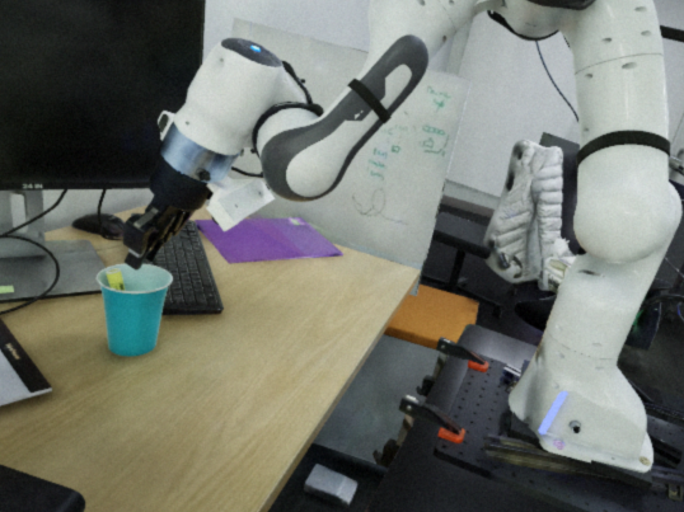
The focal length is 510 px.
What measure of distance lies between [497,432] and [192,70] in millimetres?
832

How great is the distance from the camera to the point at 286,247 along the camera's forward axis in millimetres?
1308

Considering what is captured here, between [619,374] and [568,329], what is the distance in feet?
0.391

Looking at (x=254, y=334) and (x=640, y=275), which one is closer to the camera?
(x=640, y=275)

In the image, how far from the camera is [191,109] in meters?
0.658

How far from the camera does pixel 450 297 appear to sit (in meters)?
1.718

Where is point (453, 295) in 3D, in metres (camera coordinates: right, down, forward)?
(0.408, 0.140, 1.741)

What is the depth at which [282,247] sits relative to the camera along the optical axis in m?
1.304

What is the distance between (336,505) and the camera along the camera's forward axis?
1521 mm

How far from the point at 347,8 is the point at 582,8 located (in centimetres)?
200.1

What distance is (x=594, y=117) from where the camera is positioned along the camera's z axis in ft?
1.927

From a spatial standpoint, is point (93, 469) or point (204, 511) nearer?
point (204, 511)

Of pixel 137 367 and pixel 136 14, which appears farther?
pixel 136 14

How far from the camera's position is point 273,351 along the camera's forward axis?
889 millimetres

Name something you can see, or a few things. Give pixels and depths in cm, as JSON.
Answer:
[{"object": "small box", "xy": [323, 488], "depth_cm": 153.5}, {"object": "blue cup", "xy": [146, 304], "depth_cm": 78.8}, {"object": "purple sheet", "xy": [298, 244], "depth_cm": 133.5}]

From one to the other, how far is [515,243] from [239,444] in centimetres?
202.7

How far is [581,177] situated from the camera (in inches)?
23.64

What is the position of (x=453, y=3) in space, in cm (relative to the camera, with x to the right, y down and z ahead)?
(14.4, -31.5, 61.5)
